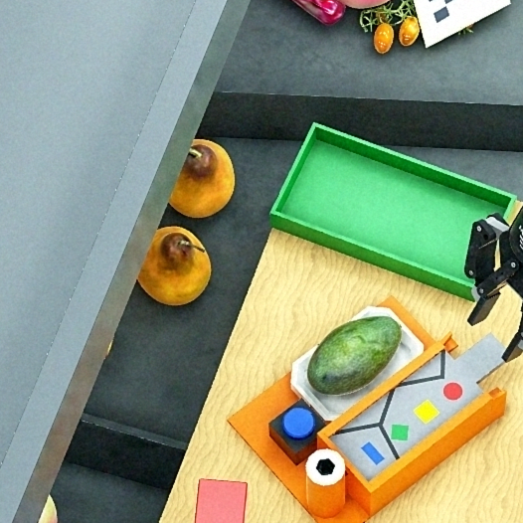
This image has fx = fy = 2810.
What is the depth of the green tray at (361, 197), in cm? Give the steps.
Real size ≈ 11.3 cm
Edges: (372, 264), (412, 158)
Apparent size = √((412 − 372)² + (264 − 158)²) = 113 px
Distance = focal length × real size / apparent size = 2810 × 11.3 / 113 = 281.0 cm
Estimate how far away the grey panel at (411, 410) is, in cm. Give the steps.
Real size ≈ 18.2 cm
Edges: (348, 460), (499, 342)
Apparent size = √((499 − 348)² + (460 − 342)²) = 192 px
Distance = focal length × real size / apparent size = 2810 × 18.2 / 192 = 266.4 cm
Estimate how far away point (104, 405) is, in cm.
272.8
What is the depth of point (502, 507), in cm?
258.2
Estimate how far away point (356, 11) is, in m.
2.93
